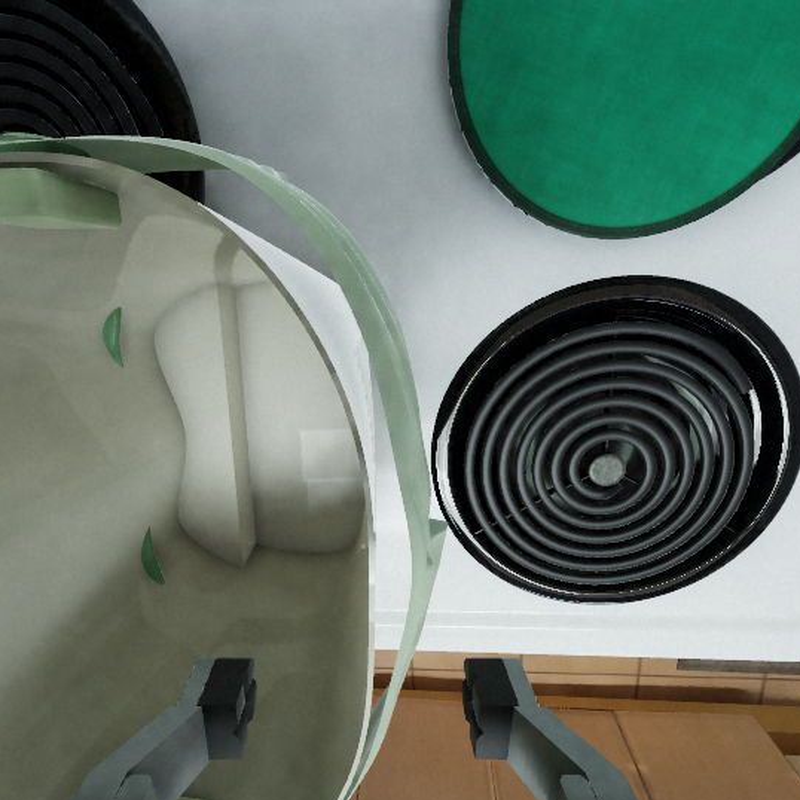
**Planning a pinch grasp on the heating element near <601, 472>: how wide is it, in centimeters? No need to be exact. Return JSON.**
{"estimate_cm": 19}

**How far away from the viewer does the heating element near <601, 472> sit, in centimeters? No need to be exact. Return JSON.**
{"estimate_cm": 31}

